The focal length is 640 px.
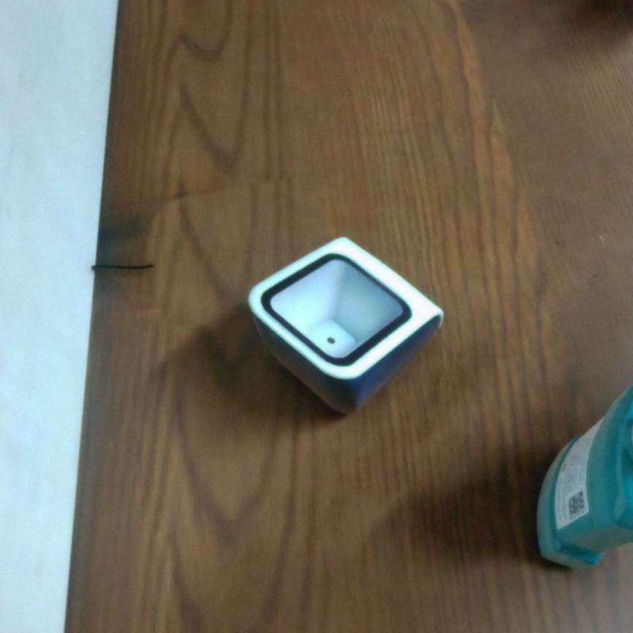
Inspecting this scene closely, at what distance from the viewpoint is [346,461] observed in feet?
1.414

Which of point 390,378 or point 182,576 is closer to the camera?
point 182,576

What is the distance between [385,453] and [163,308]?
201 millimetres

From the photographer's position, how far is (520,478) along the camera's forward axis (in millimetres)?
422

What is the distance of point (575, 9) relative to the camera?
25.18 inches

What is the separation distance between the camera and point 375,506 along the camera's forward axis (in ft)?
1.367

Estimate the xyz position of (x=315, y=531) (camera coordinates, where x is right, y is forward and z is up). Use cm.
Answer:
(-0.1, 41.0, -13.9)

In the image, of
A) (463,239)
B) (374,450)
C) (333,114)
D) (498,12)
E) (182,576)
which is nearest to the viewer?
(182,576)

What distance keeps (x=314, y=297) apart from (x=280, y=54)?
1.019ft

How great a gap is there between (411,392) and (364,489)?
77 mm

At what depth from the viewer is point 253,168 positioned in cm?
55.5

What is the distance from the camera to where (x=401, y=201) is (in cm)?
53.3

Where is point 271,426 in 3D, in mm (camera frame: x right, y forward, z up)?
(-31, 445, -76)

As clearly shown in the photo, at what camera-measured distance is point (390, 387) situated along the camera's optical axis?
455mm

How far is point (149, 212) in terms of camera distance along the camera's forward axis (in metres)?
0.535

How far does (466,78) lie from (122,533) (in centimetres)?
48.6

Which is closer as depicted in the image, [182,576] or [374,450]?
[182,576]

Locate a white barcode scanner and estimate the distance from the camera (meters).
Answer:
(384, 324), 0.419 meters
